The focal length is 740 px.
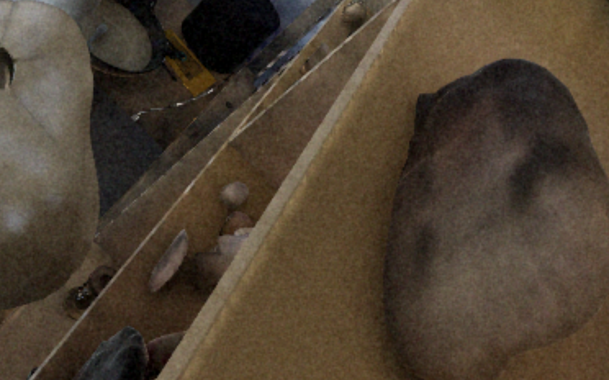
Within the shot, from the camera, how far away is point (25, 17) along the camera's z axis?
39.2 centimetres

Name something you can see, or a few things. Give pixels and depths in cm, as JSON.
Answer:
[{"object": "pink shell", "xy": [172, 257], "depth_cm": 51.7}, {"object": "yellow envelope", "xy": [192, 67], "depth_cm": 143.7}, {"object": "black speaker", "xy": [231, 23], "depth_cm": 139.0}]

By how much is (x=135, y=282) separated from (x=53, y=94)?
17.0cm

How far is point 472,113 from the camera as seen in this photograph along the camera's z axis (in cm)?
25.9

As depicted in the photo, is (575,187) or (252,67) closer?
(575,187)

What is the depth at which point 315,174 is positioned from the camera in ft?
0.790

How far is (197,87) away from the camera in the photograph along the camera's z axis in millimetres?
1418

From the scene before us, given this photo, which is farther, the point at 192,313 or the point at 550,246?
the point at 192,313

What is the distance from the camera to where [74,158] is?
1.251 feet

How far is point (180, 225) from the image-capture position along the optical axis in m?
0.564

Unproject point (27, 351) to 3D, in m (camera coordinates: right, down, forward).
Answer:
(-0.345, 0.201, 0.942)

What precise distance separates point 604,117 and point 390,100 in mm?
245

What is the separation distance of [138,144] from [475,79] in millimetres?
1007

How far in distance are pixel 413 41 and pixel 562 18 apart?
23.9cm

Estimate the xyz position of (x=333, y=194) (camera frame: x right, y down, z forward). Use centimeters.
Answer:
(0.9, 0.1, 24.2)

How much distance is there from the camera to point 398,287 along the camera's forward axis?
225mm

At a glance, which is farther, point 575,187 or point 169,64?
point 169,64

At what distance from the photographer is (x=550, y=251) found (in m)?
0.182
